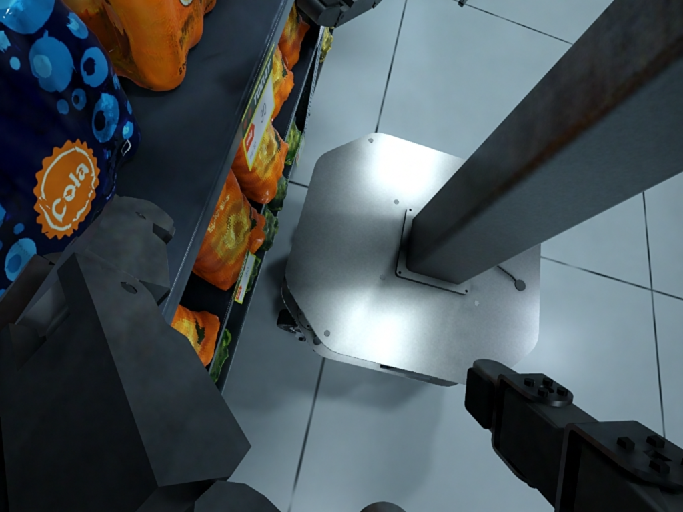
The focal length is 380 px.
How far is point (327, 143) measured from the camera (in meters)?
1.417

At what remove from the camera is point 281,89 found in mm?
838

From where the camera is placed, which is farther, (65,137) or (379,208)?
(379,208)

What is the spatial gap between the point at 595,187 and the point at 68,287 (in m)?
0.533

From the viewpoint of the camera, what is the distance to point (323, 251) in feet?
2.739

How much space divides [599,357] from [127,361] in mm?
1646

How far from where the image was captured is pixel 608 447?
0.354 ft

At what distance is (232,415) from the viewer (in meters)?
0.071

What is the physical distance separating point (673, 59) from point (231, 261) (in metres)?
0.618

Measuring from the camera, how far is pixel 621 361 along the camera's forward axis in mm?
1369

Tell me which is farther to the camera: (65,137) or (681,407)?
(681,407)

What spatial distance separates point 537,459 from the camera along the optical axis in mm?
138

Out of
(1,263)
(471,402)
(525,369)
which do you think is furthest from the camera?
(525,369)

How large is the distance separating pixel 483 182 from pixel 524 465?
485mm

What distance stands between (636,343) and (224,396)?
1.467m

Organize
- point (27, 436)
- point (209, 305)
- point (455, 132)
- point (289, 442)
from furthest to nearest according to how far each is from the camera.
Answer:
1. point (455, 132)
2. point (289, 442)
3. point (209, 305)
4. point (27, 436)

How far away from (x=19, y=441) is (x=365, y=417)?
1169 mm

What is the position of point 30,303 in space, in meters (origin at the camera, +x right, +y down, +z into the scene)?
(-0.073, 0.011, 0.089)

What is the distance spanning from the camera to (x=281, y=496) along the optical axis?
3.360ft

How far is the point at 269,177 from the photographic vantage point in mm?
757

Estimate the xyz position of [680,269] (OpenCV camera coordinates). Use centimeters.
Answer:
(140.0, 5.4, 156.4)

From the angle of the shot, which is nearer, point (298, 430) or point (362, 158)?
point (362, 158)

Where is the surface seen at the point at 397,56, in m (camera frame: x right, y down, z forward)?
(0.240, -0.860, 1.632)
